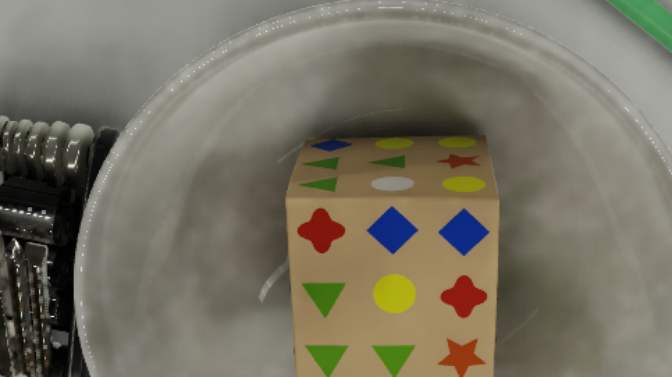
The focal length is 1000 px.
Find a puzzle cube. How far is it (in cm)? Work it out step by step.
Pixel: (370, 283)
Edge pixels: (289, 259), (498, 259)
Apparent size = 498 − 289 = 209 px
Actual size ≈ 5.3 cm
Depth = focal length × actual size / apparent size = 1000 × 5.3 / 209 = 25.4 cm
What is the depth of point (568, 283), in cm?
30.3
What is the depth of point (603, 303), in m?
0.29
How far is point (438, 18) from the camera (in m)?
0.21
